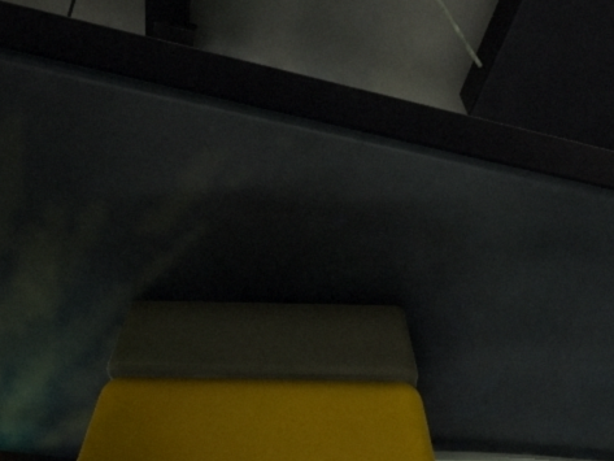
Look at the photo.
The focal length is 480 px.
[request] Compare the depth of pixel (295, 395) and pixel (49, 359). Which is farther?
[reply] Pixel (49, 359).
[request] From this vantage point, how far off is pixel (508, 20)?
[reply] 69.9 cm.
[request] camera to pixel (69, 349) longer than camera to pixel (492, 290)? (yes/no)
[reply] Yes.
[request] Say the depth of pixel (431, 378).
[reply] 14.6 cm.
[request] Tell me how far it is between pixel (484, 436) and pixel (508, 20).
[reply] 69.9 cm.
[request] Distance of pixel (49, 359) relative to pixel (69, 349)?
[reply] 0.9 cm.
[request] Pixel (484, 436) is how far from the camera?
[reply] 16.7 cm.
